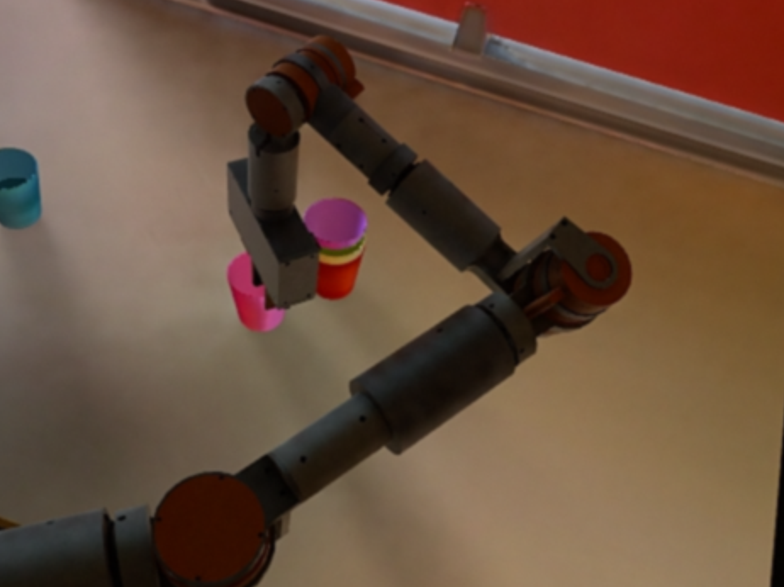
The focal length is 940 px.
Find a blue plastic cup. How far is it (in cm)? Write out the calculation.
Location: (9, 184)
Opposite edges: (2, 148), (9, 228)
Apparent span = √((9 − 2)² + (228 − 148)²) = 80 px
True span ≈ 10.2 cm
Distance from the camera = focal length × true span / apparent span = 940 × 10.2 / 80 = 119.8 cm
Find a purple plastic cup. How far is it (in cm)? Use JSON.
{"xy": [350, 221], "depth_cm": 117.2}
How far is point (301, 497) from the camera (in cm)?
71.9
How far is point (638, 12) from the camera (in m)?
1.402
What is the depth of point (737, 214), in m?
1.427
